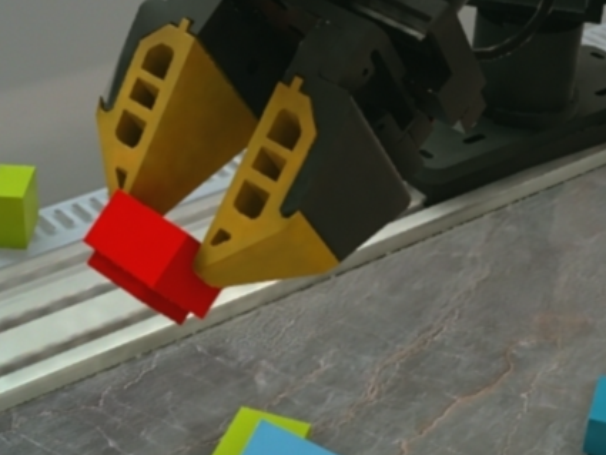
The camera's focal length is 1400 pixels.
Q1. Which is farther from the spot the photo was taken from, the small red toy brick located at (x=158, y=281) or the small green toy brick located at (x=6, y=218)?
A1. the small green toy brick

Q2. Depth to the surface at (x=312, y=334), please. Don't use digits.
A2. sixty-seven centimetres

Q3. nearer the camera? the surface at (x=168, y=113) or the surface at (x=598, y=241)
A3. the surface at (x=168, y=113)

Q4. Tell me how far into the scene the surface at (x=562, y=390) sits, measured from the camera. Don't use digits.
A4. sixty-four centimetres

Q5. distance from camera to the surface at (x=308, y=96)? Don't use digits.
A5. forty centimetres

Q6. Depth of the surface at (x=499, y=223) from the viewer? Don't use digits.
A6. seventy-six centimetres

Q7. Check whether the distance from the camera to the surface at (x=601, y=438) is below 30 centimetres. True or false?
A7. false

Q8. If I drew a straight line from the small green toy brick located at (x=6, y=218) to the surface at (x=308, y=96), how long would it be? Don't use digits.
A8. thirty-four centimetres

